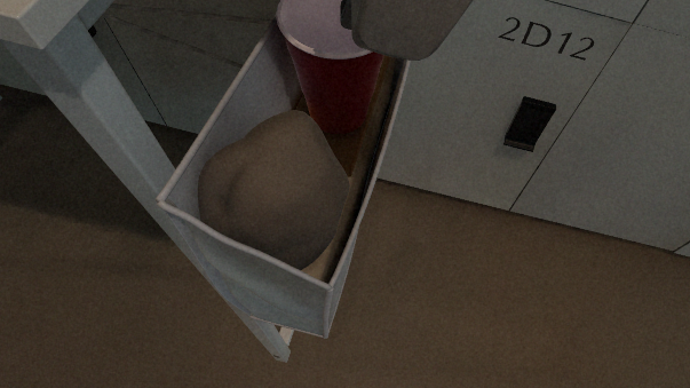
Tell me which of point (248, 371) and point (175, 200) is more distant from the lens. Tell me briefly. Point (248, 371), it's more distant.
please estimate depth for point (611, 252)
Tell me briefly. Maybe 90.3 cm.
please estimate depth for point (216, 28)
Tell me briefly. The camera is 74.8 cm from point (216, 28).
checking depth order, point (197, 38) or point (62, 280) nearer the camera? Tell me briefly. Looks like point (197, 38).
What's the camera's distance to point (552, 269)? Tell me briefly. I'd say 89.2 cm.
